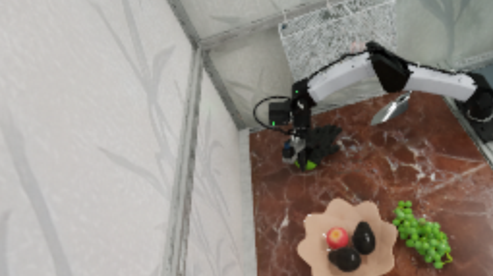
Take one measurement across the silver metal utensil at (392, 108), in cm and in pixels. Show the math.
Actual size ≈ 14.1 cm
Edge pixels: (371, 122), (407, 100)
Size in pixels = sqrt((407 - 371)^2 + (122 - 100)^2) = 42 px
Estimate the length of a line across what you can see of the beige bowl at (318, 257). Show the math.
Actual size ≈ 22.4 cm
Edge pixels: (303, 239), (392, 249)
Size in pixels = sqrt((392 - 303)^2 + (249 - 239)^2) = 90 px
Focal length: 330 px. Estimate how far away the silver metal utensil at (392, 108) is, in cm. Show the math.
Depth = focal length * actual size / size in pixels = 330 * 14.1 / 42 = 110.8 cm
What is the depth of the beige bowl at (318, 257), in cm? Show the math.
Depth = focal length * actual size / size in pixels = 330 * 22.4 / 90 = 82.1 cm
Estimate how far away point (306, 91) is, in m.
0.90
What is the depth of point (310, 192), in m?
1.04
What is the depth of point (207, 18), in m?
1.03
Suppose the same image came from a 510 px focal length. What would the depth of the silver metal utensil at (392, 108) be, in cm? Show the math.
Depth = focal length * actual size / size in pixels = 510 * 14.1 / 42 = 171.2 cm
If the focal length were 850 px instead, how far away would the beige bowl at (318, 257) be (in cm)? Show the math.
Depth = focal length * actual size / size in pixels = 850 * 22.4 / 90 = 211.6 cm
